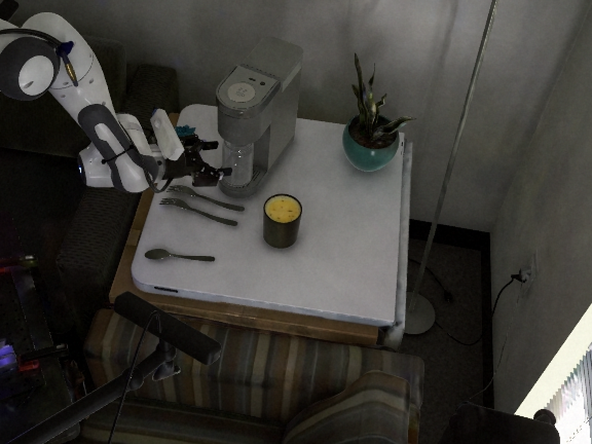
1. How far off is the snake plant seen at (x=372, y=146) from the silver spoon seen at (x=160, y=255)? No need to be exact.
0.6 metres.
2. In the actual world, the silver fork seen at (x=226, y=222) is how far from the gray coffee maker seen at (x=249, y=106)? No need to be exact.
0.3 metres.
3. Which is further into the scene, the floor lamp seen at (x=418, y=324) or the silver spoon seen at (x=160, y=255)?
The floor lamp.
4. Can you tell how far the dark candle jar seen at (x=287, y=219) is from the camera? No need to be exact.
1.8 metres.
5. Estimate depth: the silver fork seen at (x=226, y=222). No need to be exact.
1.9 metres.
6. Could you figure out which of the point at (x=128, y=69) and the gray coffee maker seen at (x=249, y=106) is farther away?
The point at (x=128, y=69).
